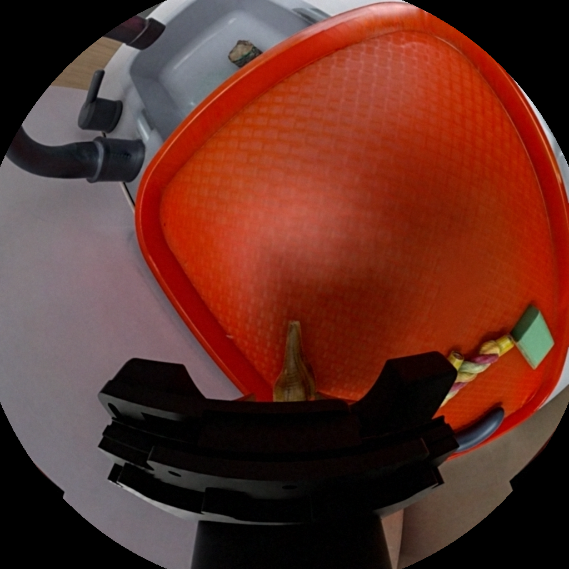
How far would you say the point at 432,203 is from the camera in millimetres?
90

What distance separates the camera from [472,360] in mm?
102

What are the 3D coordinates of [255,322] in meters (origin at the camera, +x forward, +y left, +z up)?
(0.148, 0.020, -0.027)

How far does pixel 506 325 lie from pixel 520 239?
6.4cm

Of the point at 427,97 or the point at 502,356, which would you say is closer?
the point at 427,97

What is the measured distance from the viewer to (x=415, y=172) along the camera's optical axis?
8.8 centimetres

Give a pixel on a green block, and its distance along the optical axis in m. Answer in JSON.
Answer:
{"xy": [520, 329], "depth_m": 0.083}

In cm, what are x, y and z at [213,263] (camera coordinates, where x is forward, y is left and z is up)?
(14.1, 5.0, 1.5)

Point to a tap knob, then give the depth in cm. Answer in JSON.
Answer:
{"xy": [115, 113], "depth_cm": 11.7}

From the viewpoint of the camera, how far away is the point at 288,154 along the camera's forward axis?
104mm

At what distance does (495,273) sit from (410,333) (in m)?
0.073

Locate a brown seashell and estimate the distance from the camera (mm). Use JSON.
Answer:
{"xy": [298, 381], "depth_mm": 133}

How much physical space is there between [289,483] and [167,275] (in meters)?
0.156

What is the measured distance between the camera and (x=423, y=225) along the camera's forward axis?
0.096 metres

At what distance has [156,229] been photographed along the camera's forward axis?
0.465 ft

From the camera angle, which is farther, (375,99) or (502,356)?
(502,356)

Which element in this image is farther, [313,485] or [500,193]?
[500,193]

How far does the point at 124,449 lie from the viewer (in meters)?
0.026

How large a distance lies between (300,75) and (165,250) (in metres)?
0.155

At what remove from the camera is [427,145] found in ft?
0.261
